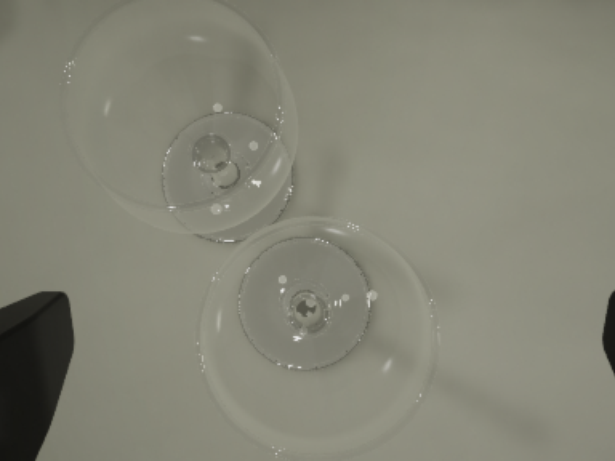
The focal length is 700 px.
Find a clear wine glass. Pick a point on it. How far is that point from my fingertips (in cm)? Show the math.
Where the fingertips would meet: at (337, 322), depth ≈ 11.3 cm
Clear wine glass: at (309, 314), depth ≈ 22.6 cm
Ahead = object depth − fingertip depth = 22.6 − 11.3 = 11.3 cm
Right of the fingertips ≈ -0.1 cm
Down from the fingertips ≈ 1.2 cm
Straight-line distance = √(ahead² + right² + down²) = √(11.3² + (-0.1)² + 1.2²) = 11.4 cm
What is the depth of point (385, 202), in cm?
29.3
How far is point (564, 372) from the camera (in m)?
0.290
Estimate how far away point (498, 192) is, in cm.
29.3
